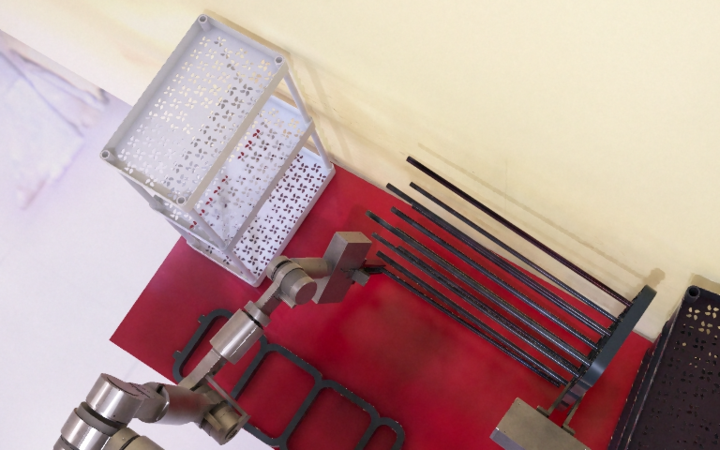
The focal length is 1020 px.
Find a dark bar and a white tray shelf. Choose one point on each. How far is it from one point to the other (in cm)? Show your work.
Dark bar: pixel (562, 259), depth: about 184.5 cm
White tray shelf: pixel (133, 122), depth: about 198.7 cm
Difference across the image: about 84.6 cm
Depth difference = 198.7 - 184.5 = 14.2 cm
Straight-line distance = sqrt(difference across the image^2 + depth difference^2) = sqrt(84.6^2 + 14.2^2) = 85.8 cm
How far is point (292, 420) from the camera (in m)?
2.31
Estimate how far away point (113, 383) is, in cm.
168.0
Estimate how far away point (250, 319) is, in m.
2.12
